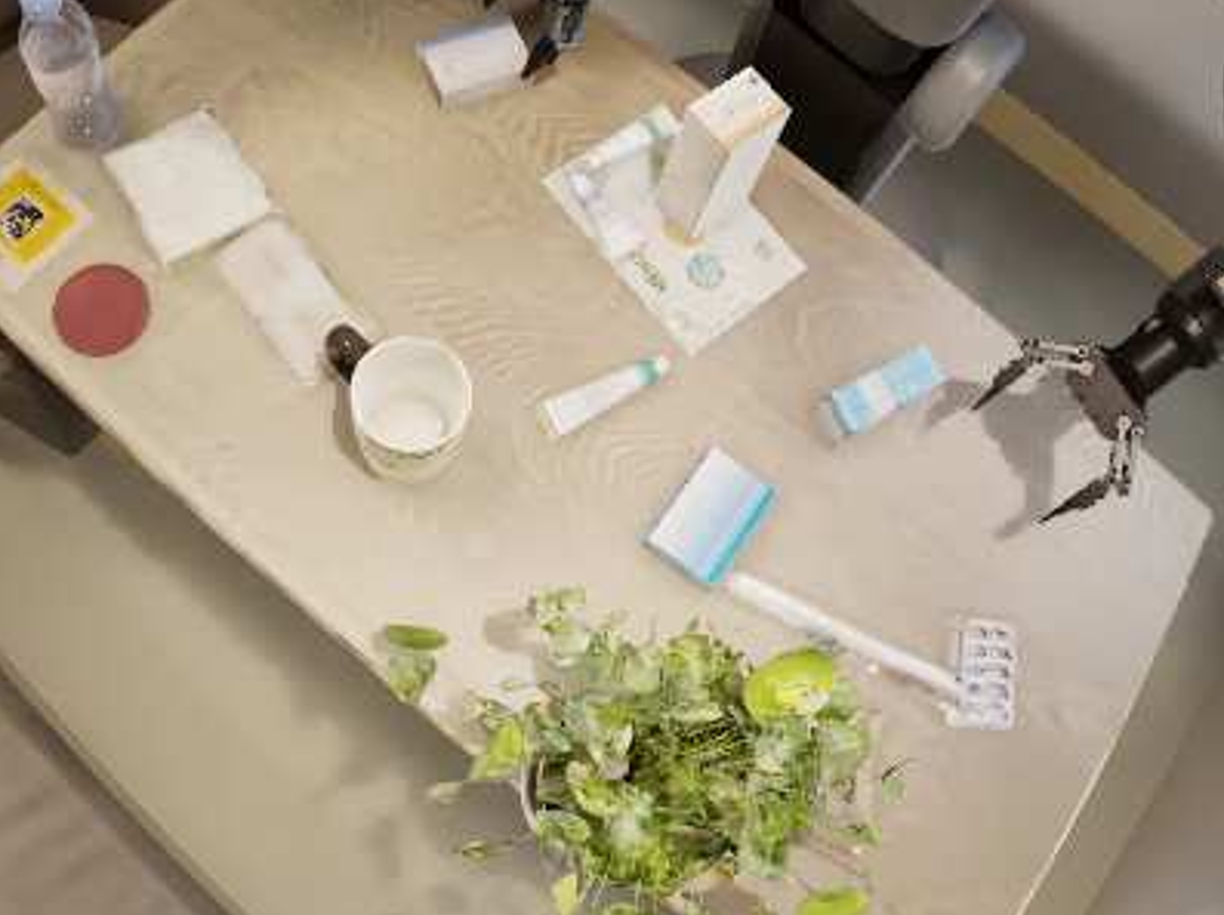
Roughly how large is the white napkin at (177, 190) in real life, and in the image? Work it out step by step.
True size ≈ 11.4 cm
Opposite edges: (134, 215), (240, 154)
Size in pixels = sqrt((240 - 134)^2 + (215 - 154)^2) = 122 px
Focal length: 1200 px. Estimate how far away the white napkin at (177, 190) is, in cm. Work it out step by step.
Distance = focal length * true size / size in pixels = 1200 * 11.4 / 122 = 112.1 cm
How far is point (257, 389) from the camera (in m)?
1.02
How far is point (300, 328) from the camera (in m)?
1.03
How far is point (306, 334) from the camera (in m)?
1.03
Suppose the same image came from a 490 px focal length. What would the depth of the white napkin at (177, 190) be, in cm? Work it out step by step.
Distance = focal length * true size / size in pixels = 490 * 11.4 / 122 = 45.8 cm
